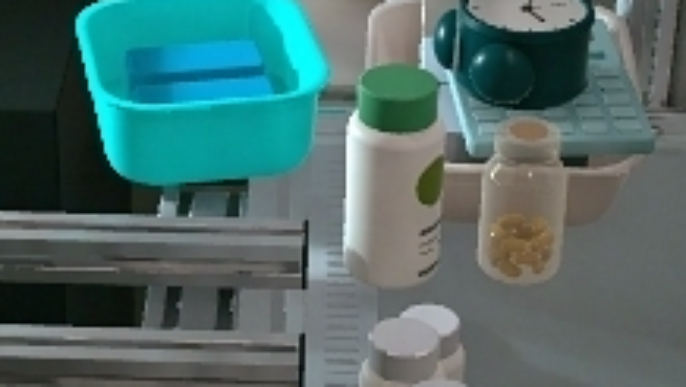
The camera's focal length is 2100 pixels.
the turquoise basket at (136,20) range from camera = 1.38 m
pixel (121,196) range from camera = 2.20 m
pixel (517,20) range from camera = 1.24 m
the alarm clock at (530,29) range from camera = 1.23 m
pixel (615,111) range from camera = 1.25 m
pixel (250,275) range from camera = 1.19 m
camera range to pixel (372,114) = 1.15 m
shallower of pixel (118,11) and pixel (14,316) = pixel (118,11)
